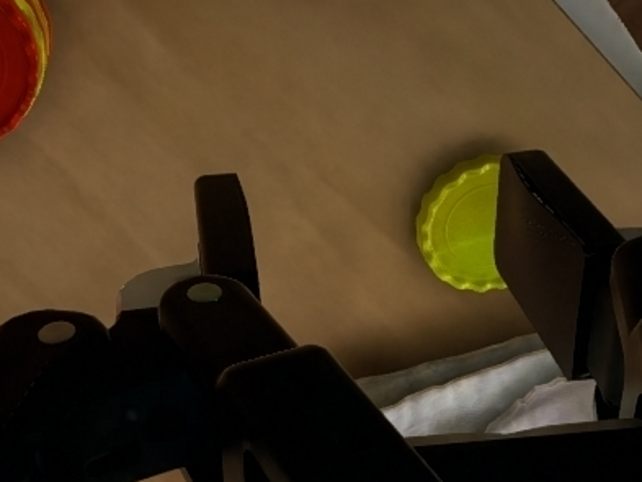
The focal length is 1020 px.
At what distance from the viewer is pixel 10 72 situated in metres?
0.178

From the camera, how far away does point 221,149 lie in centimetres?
22.1

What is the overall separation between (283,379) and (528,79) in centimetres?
14.4

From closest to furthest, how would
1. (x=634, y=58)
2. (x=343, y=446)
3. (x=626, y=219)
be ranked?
(x=343, y=446)
(x=626, y=219)
(x=634, y=58)

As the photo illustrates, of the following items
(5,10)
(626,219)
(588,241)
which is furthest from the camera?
(626,219)

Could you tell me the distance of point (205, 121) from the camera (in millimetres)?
218

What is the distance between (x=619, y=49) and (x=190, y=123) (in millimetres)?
290

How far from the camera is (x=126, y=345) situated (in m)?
0.124

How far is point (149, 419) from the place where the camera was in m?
0.121

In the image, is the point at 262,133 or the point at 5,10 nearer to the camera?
the point at 5,10

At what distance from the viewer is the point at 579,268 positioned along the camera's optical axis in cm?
14.2

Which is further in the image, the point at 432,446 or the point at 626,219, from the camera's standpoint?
the point at 626,219

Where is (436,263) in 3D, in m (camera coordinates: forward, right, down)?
(0.237, 0.026, 0.005)

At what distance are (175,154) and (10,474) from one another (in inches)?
5.06

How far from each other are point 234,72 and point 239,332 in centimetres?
10.9

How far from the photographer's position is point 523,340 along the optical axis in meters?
0.252

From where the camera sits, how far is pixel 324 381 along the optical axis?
0.326ft

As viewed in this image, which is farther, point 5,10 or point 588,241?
point 5,10

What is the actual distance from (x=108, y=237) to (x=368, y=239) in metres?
0.059

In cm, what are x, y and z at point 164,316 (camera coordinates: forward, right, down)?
(12.1, -1.9, 0.9)

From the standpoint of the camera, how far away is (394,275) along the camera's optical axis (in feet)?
0.799

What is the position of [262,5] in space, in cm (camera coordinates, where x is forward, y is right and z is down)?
(20.9, -1.2, -4.8)
